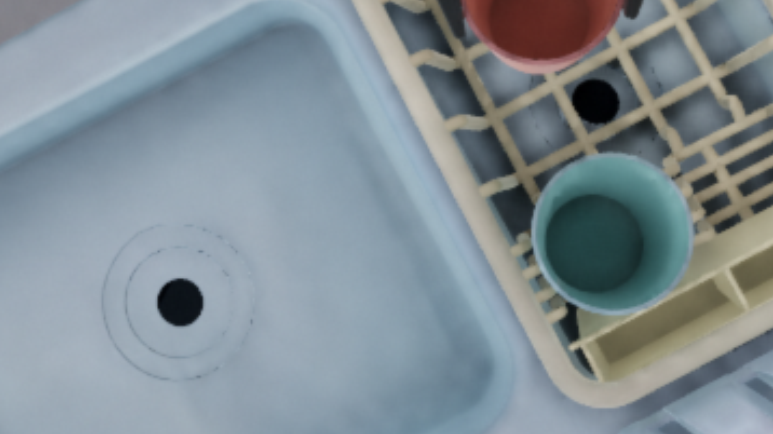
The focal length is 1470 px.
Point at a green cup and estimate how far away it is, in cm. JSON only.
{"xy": [625, 255], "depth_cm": 52.2}
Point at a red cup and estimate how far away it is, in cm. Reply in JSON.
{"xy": [530, 9], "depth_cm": 43.9}
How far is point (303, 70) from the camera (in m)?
0.56
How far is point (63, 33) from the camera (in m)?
0.52
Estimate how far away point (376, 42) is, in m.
0.50
